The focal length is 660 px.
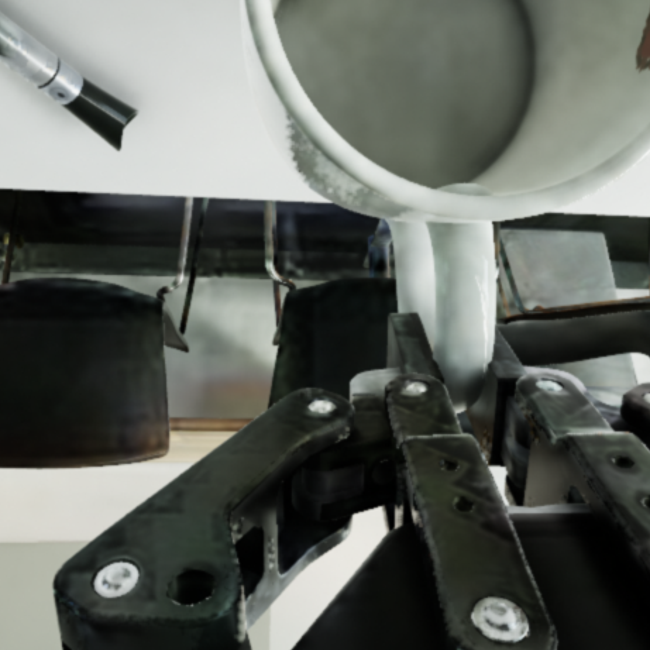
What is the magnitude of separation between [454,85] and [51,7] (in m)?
0.156

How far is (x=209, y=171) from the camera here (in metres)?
0.361

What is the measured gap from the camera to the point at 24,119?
313 millimetres

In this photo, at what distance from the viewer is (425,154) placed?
20.9 cm

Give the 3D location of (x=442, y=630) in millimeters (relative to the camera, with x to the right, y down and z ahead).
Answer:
(13, 33, 74)

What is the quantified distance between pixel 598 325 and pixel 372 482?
69.04 inches

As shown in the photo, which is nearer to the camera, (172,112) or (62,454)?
(172,112)

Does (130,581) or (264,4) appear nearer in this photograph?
(130,581)

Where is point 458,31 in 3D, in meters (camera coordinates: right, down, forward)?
(0.042, -0.093, 0.201)

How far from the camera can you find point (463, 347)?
5.39 inches

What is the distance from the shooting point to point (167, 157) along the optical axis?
34.6cm

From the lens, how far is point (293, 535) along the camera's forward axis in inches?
4.84

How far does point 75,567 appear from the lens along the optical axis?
0.278 ft

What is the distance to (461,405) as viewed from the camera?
0.148m

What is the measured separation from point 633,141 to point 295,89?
0.061 meters

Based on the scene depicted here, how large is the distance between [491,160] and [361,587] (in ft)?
0.523

